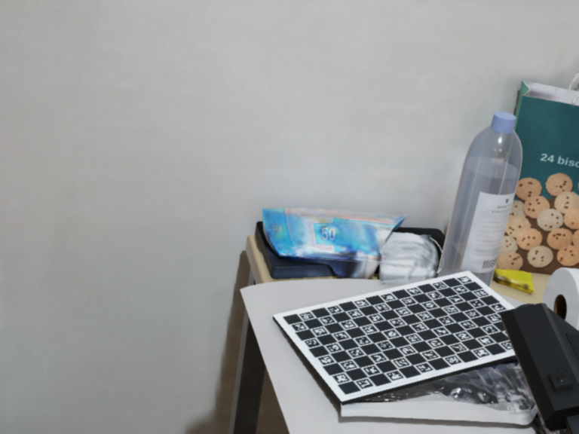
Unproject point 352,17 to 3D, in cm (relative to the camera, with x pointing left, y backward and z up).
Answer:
(-9.0, -136.9, 28.4)

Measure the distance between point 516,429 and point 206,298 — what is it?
1.940 feet

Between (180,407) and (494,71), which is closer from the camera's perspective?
(494,71)

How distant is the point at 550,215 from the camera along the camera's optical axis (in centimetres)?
144.1

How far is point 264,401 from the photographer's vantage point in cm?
165.1

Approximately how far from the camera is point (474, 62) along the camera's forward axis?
1436 millimetres

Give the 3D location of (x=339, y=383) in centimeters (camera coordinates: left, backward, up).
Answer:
(-5.8, -111.0, -19.3)

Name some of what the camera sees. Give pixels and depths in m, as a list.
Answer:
- black tray [280,267]: 1.342 m
- small yellow packet [514,277]: 1.425 m
- clear plastic bottle [473,251]: 1.343 m

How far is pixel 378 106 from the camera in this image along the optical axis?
1.439m

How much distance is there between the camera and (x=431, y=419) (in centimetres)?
110.6

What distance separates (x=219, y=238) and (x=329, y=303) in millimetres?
284

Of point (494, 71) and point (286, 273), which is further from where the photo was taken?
point (494, 71)

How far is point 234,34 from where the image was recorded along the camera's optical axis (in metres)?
1.347

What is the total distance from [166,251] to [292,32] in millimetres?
389

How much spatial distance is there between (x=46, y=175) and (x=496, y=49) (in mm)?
689

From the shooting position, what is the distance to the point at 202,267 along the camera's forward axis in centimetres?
150.8

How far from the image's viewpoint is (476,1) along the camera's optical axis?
1392mm

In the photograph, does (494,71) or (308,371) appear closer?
(308,371)
